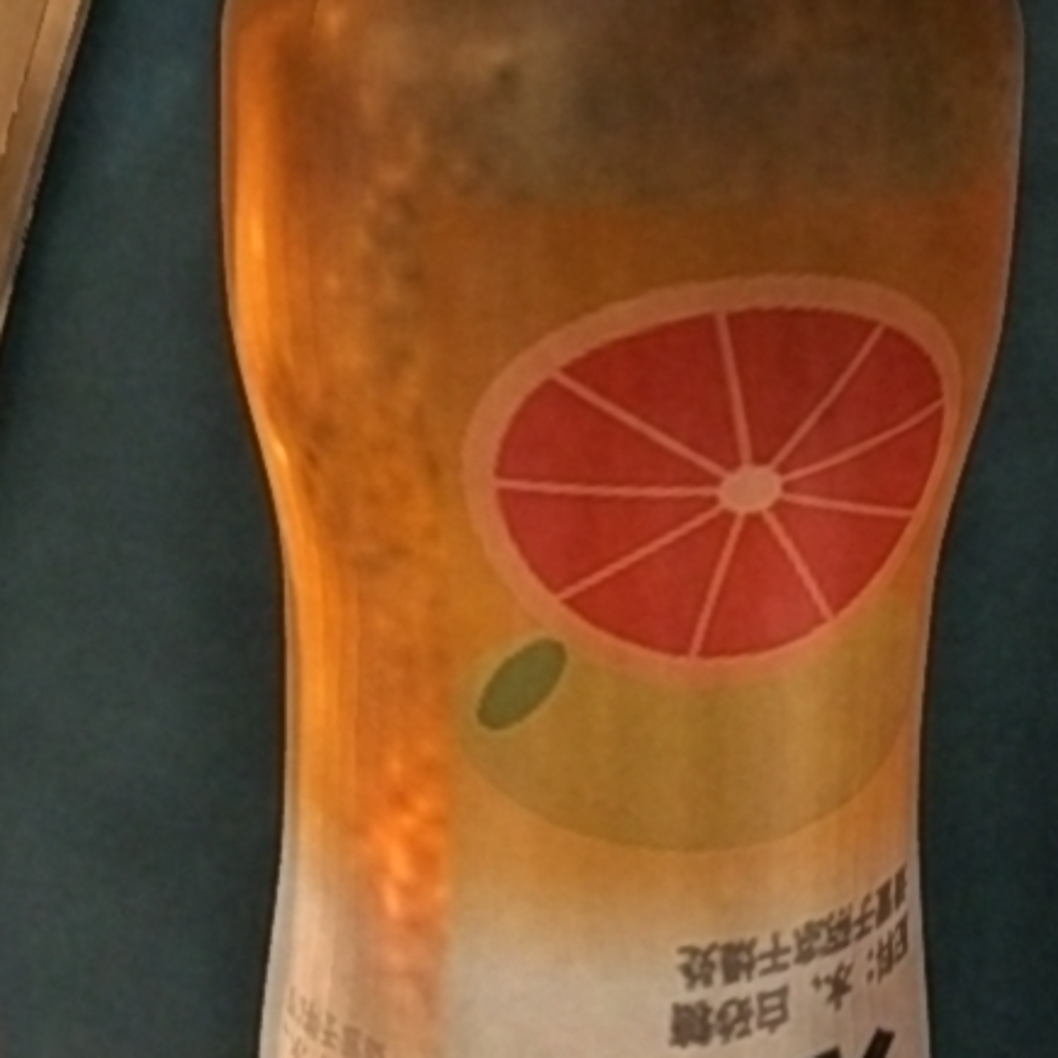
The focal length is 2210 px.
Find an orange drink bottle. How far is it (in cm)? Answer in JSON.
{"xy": [511, 392], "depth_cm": 16.5}
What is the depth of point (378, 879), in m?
0.183
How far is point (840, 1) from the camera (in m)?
0.160
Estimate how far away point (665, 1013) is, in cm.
17.9
